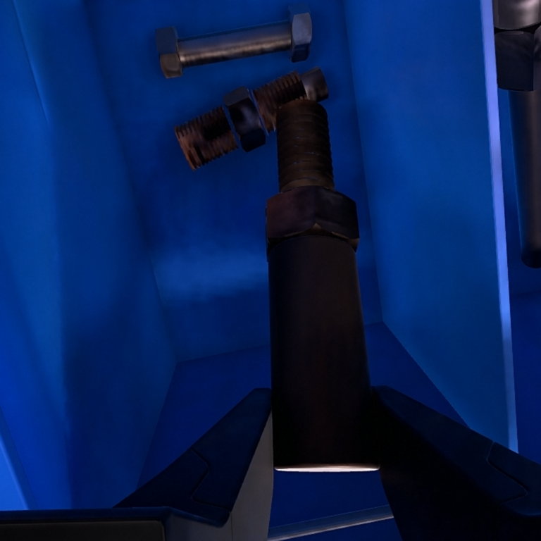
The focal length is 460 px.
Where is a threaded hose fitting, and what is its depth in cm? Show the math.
Location: (244, 116)
Edge pixels: (232, 124), (326, 86)
Span in the image = √((326 - 232)² + (124 - 86)²) = 101 px
Actual span ≈ 4.0 cm
Depth = focal length × actual span / span in the image = 460 × 4.0 / 101 = 18.2 cm
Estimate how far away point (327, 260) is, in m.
0.106
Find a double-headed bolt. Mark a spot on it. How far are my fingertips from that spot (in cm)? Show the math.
Where the fingertips would meet: pixel (311, 409), depth ≈ 10.8 cm
Double-headed bolt: pixel (275, 35), depth ≈ 17.9 cm
Ahead = object depth - fingertip depth = 17.9 - 10.8 = 7.1 cm
Right of the fingertips ≈ -0.8 cm
Down from the fingertips ≈ -12.3 cm
Distance = √(ahead² + right² + down²) = √(7.1² + (-0.8)² + (-12.3)²) = 14.2 cm
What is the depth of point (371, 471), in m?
0.128
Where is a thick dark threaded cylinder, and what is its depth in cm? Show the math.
Location: (304, 275)
Edge pixels: (268, 288), (359, 284)
Span in the image = √((359 - 268)² + (288 - 284)²) = 91 px
Actual span ≈ 2.2 cm
Depth = focal length × actual span / span in the image = 460 × 2.2 / 91 = 11.1 cm
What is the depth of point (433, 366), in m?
0.160
